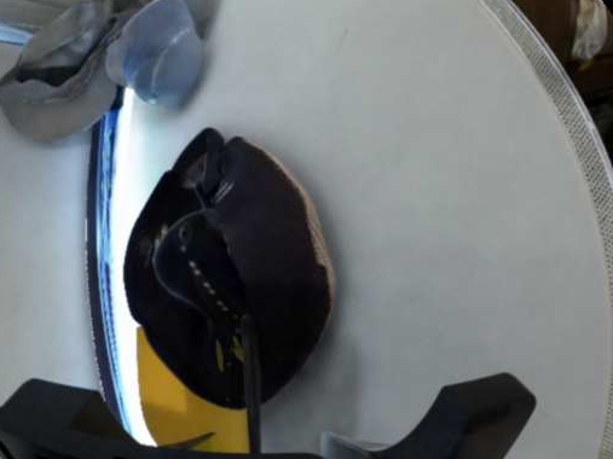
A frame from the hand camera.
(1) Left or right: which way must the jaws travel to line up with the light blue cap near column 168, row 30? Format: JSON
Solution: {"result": "left"}
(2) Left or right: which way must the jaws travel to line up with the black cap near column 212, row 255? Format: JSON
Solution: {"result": "left"}
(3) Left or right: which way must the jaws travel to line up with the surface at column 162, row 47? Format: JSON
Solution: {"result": "left"}
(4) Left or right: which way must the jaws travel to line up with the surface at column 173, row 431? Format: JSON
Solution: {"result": "left"}
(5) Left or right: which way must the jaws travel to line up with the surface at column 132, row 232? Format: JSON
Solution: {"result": "left"}
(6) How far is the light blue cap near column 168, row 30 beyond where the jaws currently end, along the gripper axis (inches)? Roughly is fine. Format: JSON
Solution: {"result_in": 7}
